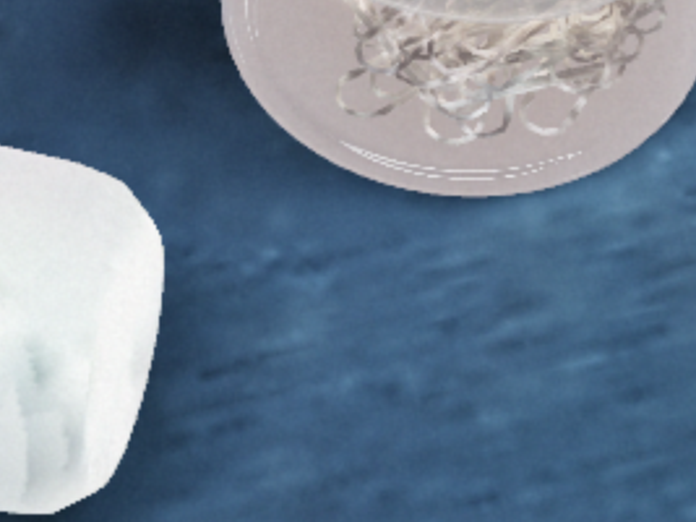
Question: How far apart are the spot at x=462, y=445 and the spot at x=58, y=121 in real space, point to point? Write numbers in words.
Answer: Sixty-five millimetres

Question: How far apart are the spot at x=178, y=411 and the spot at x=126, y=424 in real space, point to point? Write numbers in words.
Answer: Nine millimetres

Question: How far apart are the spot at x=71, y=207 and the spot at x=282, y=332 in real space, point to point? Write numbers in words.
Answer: Forty-one millimetres

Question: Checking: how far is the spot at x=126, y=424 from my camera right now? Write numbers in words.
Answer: Three hundred six millimetres

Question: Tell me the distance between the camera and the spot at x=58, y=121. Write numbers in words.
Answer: Three hundred thirty-six millimetres

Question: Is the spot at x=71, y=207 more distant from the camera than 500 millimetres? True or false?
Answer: False

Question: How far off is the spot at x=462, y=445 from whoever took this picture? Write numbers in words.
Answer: Three hundred ten millimetres

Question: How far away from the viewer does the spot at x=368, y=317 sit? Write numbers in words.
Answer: Three hundred twenty millimetres

